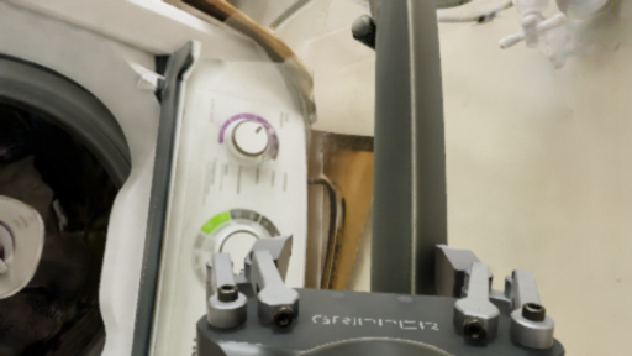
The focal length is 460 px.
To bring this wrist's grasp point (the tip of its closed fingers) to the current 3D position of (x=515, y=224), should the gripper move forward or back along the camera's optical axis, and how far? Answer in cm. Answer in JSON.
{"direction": "forward", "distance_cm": 23.8}

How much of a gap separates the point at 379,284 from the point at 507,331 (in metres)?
0.082

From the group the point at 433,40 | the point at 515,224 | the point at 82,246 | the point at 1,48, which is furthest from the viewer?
the point at 82,246

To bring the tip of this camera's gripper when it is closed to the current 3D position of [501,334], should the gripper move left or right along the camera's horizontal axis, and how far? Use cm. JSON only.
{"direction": "right", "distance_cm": 2.6}

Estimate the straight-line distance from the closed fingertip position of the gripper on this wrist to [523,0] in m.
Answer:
0.282

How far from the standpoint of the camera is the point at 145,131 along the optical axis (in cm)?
57.0

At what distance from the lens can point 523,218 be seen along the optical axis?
1.532ft

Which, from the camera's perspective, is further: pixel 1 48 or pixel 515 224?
pixel 1 48

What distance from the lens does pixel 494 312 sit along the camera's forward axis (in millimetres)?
117

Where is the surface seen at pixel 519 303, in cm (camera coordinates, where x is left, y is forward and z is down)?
(-5.4, 12.4, 3.4)

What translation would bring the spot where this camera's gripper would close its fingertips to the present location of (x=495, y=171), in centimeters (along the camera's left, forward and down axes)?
(-17.2, 26.5, -3.8)

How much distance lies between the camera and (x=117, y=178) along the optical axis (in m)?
0.696

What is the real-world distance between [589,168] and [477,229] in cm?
12.4

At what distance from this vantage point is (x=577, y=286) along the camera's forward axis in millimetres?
419

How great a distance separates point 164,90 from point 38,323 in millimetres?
577

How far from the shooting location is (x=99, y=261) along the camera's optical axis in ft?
2.944

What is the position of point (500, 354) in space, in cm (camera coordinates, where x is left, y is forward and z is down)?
(-4.4, 11.0, 4.2)

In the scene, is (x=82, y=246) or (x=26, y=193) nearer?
(x=26, y=193)

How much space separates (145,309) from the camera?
462 mm

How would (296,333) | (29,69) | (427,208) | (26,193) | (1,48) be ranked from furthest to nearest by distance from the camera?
1. (26,193)
2. (29,69)
3. (1,48)
4. (427,208)
5. (296,333)

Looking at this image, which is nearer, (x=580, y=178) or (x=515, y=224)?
(x=580, y=178)

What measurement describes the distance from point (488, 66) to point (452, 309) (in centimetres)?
46.1

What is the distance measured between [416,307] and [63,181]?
3.164ft

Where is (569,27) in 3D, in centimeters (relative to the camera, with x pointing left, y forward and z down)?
(-25.9, 47.2, -15.3)

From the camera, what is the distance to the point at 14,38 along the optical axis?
494mm

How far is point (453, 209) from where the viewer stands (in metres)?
0.527

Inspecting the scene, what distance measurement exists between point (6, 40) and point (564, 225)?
60.0cm
